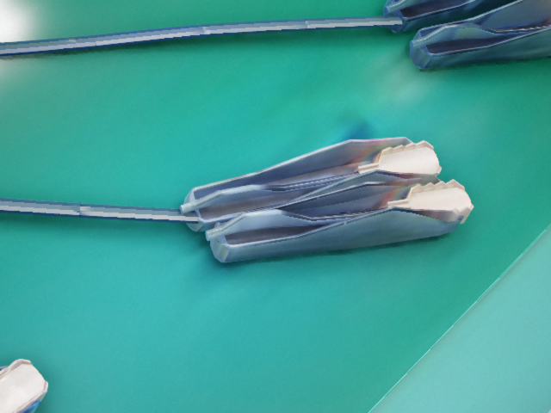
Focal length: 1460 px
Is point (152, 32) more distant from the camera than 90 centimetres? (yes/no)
no
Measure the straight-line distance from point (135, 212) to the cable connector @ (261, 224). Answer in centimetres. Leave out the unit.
5.5
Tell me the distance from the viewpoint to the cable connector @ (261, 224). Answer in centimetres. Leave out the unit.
63.8
